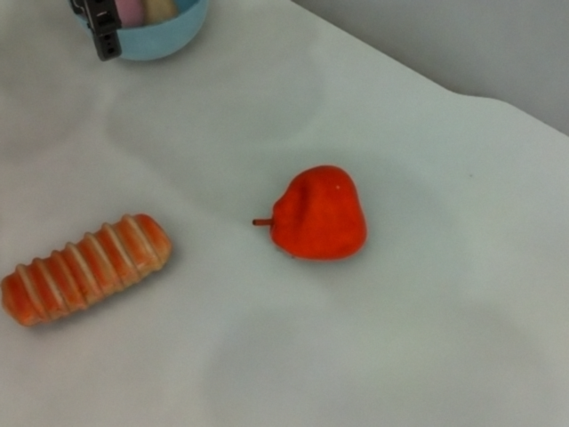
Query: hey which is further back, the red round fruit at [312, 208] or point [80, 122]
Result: point [80, 122]
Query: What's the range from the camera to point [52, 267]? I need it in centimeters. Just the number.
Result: 81.2
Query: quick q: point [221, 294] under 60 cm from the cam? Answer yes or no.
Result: No.
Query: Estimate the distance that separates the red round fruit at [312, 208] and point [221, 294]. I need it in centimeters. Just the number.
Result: 11.2
